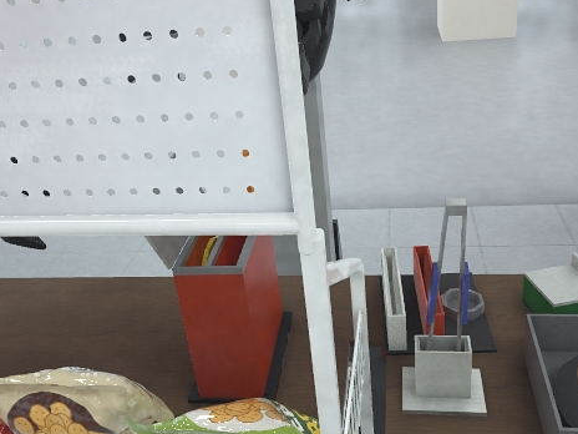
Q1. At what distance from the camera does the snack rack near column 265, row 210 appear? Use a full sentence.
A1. Measured from the camera, the snack rack near column 265, row 210 is 41.6 cm away.

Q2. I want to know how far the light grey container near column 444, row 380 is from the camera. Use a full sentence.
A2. The distance between the camera and the light grey container near column 444, row 380 comes out to 69.4 cm.

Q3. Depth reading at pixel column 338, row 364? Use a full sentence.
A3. Pixel column 338, row 364 sits 78.2 cm from the camera.

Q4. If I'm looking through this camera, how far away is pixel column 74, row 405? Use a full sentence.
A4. Along the camera's viewing axis, pixel column 74, row 405 is 56.7 cm out.

